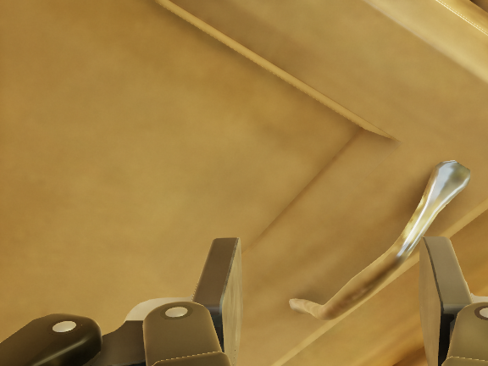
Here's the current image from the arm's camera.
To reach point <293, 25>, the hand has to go left.
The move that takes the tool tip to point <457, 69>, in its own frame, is 3.9cm right, 4.0cm up and 6.1cm forward.
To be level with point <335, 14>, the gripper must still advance 6.1cm.
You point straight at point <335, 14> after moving 0.2cm right and 5.6cm up.
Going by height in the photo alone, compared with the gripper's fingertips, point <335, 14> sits higher.
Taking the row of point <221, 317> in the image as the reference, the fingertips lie above it.
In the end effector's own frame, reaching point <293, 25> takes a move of 1.1cm left, 5.3cm up and 6.5cm forward.
